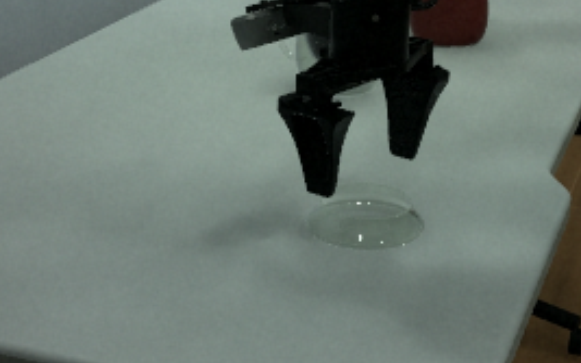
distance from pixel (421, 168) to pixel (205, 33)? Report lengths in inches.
Approx. 18.7 inches.
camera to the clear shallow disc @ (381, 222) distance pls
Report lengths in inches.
Approx. 36.0 inches.
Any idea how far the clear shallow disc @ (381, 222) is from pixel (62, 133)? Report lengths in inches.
Approx. 14.3 inches.
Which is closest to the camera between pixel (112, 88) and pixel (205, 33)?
Pixel (112, 88).
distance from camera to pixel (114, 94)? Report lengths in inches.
Approx. 49.1 inches.
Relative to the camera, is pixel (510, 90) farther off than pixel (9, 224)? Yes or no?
Yes.
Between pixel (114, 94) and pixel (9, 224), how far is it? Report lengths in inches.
Approx. 12.7 inches.
